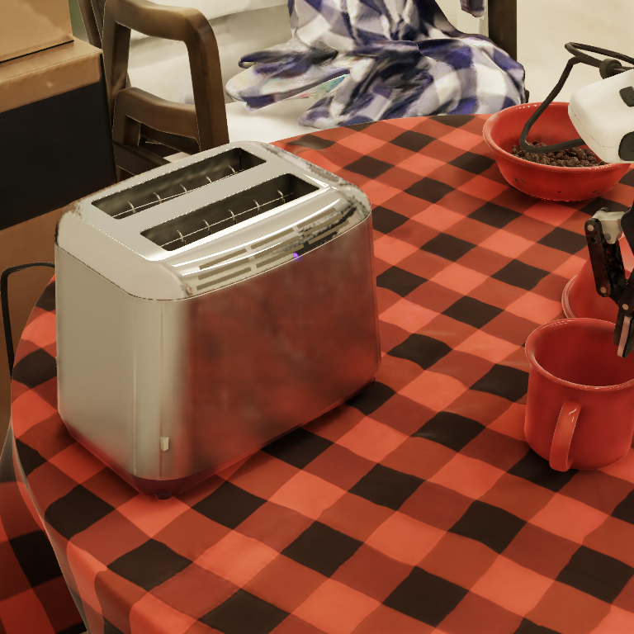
the camera and the silver toaster at <163, 337> less than 40 cm apart?
no

point <305, 192> vs point <396, 197>, which is further away
point <396, 197>

Along the viewing direction, how far away is point <251, 370>?
~90.2 cm

Which is more close to camera, the red bowl at <506, 130> or point <324, 200>?
point <324, 200>

In terms of distance from the camera, does point <518, 235> exceed point <113, 44>?
no

